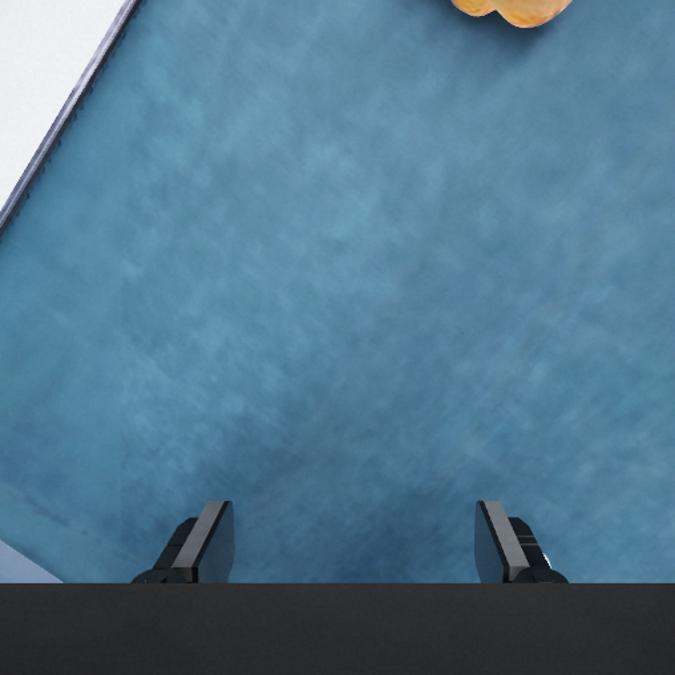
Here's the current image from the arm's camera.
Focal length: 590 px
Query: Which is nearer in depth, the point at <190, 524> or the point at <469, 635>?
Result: The point at <469, 635>
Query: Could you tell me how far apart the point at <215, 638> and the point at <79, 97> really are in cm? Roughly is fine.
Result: About 24 centimetres
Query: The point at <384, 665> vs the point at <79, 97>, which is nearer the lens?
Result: The point at <384, 665>
